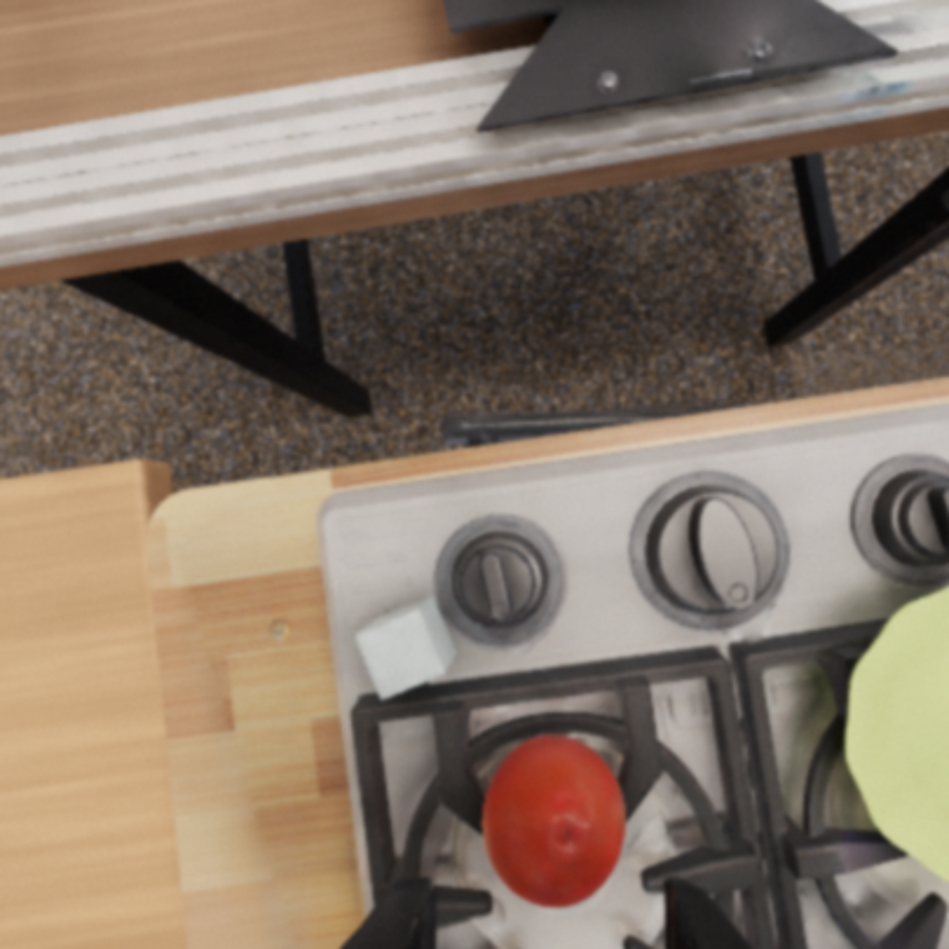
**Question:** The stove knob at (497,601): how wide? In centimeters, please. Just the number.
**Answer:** 3.5

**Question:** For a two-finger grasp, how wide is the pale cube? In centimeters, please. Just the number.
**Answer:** 3.0

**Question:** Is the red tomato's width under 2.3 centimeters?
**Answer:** no

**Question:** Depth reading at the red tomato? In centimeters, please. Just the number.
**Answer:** 14.9

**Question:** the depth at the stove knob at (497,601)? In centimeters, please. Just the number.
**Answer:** 18.0

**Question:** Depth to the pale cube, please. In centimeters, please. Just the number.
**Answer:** 17.8

